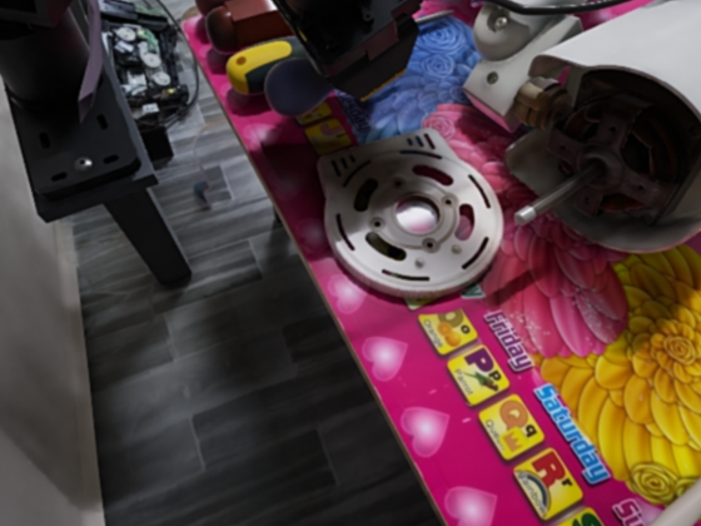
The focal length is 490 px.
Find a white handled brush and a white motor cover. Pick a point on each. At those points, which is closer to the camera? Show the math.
White handled brush: at (685, 510), depth ~ 25.1 cm
White motor cover: at (446, 272), depth ~ 30.7 cm
Depths: 25.1 < 30.7
Answer: white handled brush
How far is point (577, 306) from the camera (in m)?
0.309
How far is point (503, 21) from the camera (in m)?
0.336
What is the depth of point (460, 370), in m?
0.291
